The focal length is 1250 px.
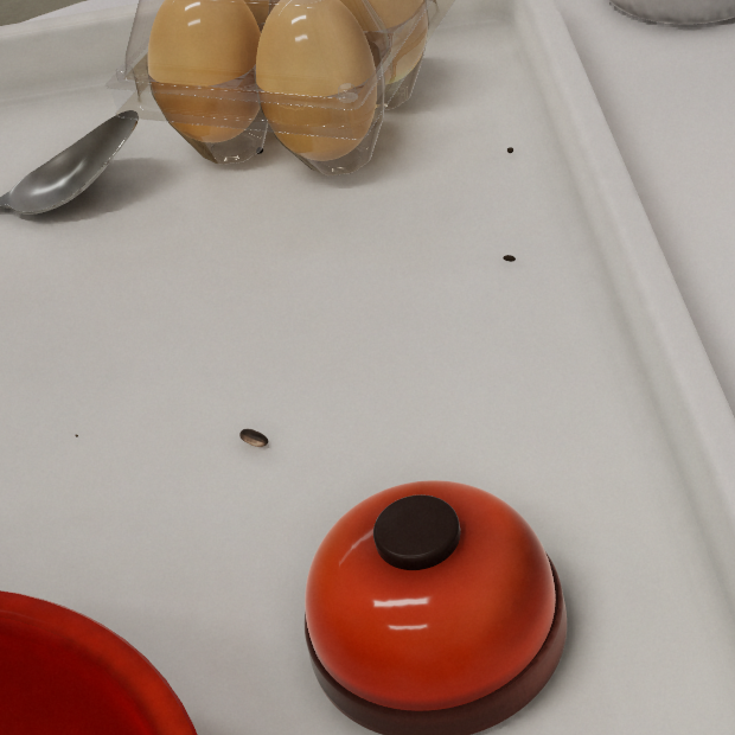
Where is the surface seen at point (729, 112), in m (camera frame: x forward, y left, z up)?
(0.515, -0.149, 0.105)

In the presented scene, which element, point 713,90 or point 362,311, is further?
point 713,90

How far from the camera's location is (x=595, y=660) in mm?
321

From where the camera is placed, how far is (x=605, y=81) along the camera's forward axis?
1.795 ft

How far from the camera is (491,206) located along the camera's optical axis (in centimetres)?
48.2

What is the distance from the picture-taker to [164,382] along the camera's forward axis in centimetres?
43.5

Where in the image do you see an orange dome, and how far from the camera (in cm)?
(454, 636), 29.4 cm

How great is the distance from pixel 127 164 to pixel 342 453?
0.204 meters

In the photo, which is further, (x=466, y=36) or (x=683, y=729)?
(x=466, y=36)

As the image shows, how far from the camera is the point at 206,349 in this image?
44.5cm

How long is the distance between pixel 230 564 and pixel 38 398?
0.110 metres

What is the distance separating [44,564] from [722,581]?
199 millimetres

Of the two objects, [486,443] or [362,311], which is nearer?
[486,443]

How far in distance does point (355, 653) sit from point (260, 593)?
6.3 cm

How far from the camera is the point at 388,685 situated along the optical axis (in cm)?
30.0

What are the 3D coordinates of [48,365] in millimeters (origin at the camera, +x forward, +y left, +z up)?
(452, 110, -1)

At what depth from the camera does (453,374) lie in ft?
1.360

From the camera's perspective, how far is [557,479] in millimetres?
372
